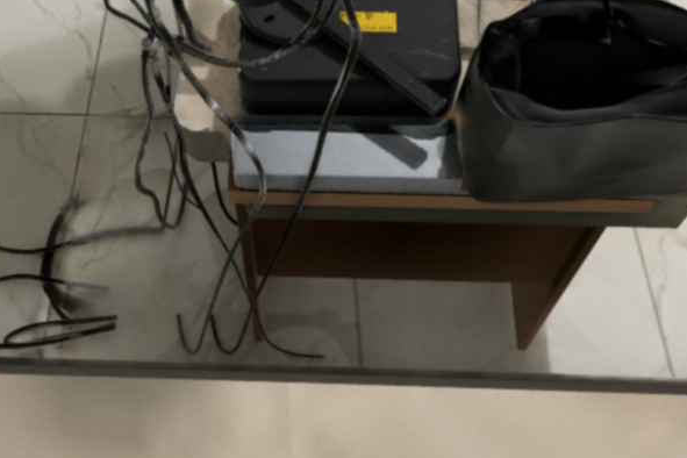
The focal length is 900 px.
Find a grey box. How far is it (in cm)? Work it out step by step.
Pixel: (434, 165)
Edge pixels: (386, 190), (388, 116)
Span in the image = sqrt((388 - 386)^2 + (190 - 116)^2) = 74 px
True span ≈ 10.2 cm
Depth = focal length * true span / span in the image = 900 * 10.2 / 74 = 124.1 cm
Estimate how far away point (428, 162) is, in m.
1.183
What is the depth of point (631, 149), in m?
1.083
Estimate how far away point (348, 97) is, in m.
1.217
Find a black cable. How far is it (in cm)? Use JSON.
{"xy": [353, 51], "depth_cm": 96.3}
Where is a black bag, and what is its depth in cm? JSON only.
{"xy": [606, 69], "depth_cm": 114.4}
